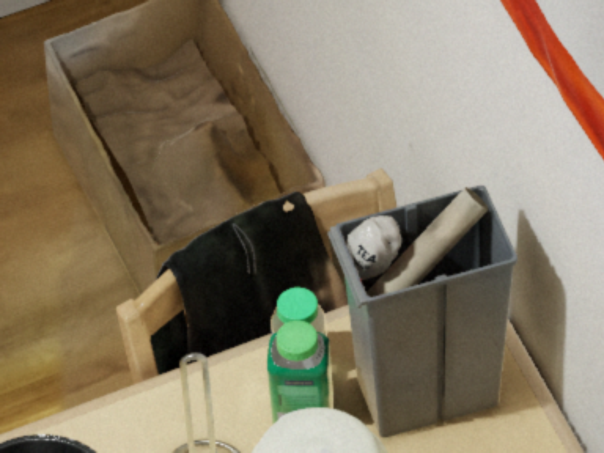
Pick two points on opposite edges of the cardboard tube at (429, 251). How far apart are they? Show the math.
True span ≈ 4.4 cm
Edge pixels: (415, 239), (439, 261)
Span in pixels = √((439 - 415)² + (261 - 239)²) = 33 px
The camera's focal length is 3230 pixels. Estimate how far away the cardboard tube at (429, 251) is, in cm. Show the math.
Depth = focal length · true span / span in pixels = 3230 · 4.4 / 33 = 430.7 cm
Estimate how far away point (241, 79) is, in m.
5.859
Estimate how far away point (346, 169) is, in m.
5.458
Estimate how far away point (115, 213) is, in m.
5.744
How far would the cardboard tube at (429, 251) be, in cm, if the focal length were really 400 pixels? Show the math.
Depth = focal length · true span / span in pixels = 400 · 4.4 / 33 = 53.3 cm
